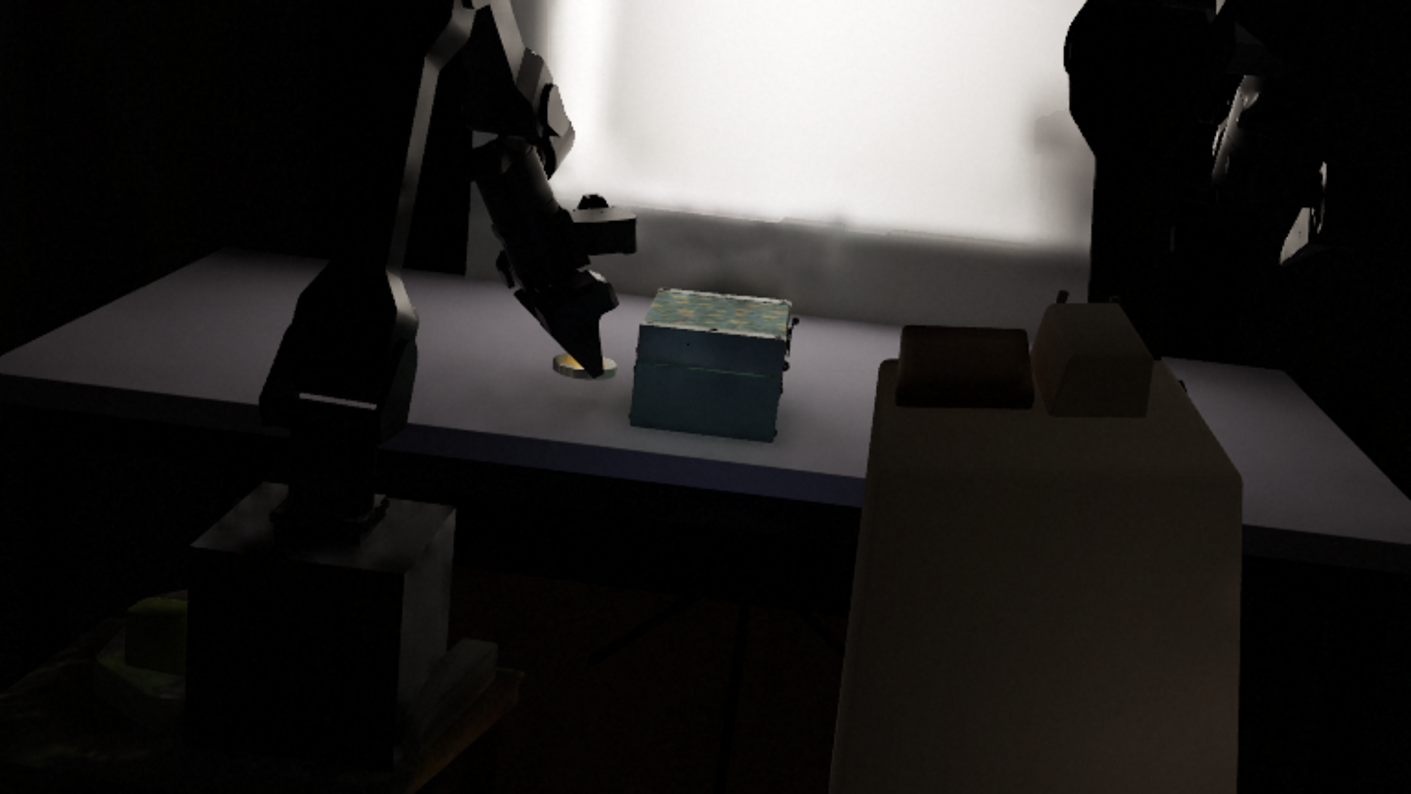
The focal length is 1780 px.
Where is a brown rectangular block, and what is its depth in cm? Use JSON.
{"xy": [970, 355], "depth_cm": 84.3}
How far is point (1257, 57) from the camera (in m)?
1.20
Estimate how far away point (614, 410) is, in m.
1.54
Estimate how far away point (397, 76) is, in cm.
118.8
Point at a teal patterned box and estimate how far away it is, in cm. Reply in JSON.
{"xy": [682, 377], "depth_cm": 148.0}
